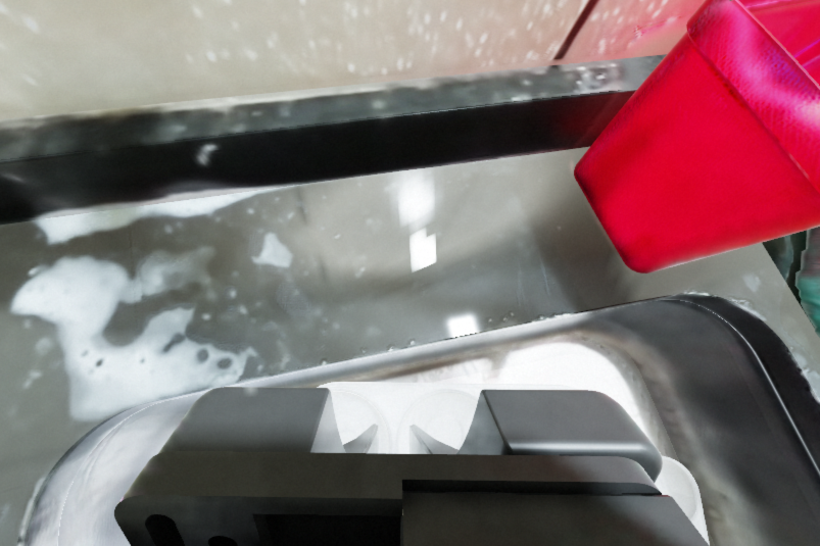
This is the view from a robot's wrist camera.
Which side of the fingers is the steel sink at 772,439 on, and how far over? Reply in plain English. -> Should be 27.9 centimetres to the right.
What's the forward offset of the steel sink at 772,439 from the fingertips along the tool axis? Reply in plain English. -> About 6.3 centimetres along the axis.
In the camera on the hand, the steel sink at 772,439 is how much up or down from the gripper center line? Reply in plain English. -> Just 7.9 centimetres down.
